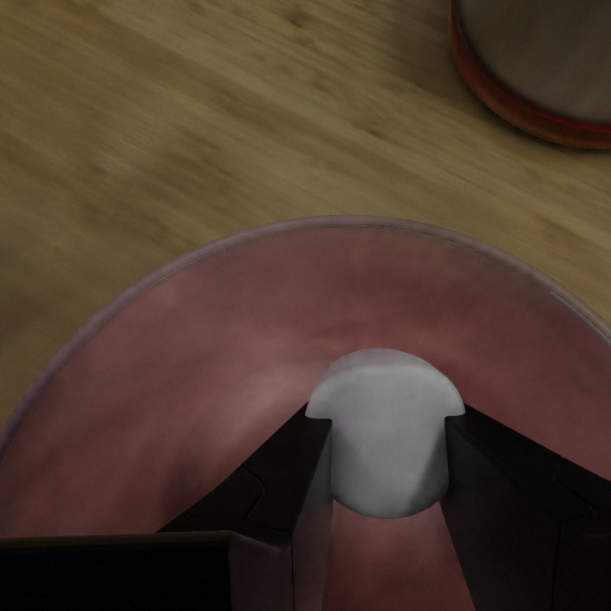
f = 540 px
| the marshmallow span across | 2.5 cm |
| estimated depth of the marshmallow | 9.4 cm |
